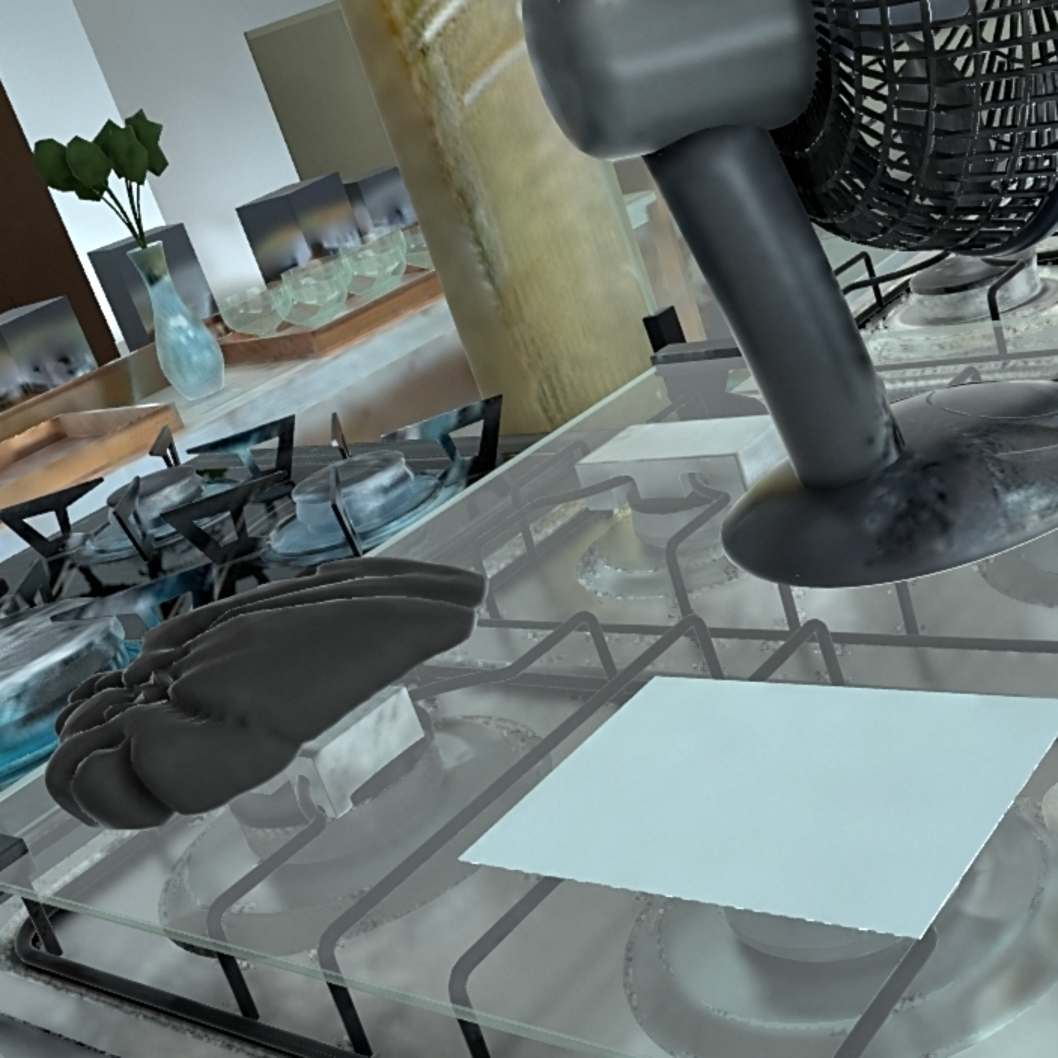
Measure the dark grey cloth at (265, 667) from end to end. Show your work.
Physical size ≈ 15.0 cm
Endpoints: (60, 805), (425, 561)
Size in pixels = sqrt((425 - 60)^2 + (805 - 561)^2) = 439 px
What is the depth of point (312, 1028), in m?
0.432
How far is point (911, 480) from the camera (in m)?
0.482
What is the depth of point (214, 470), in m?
1.151
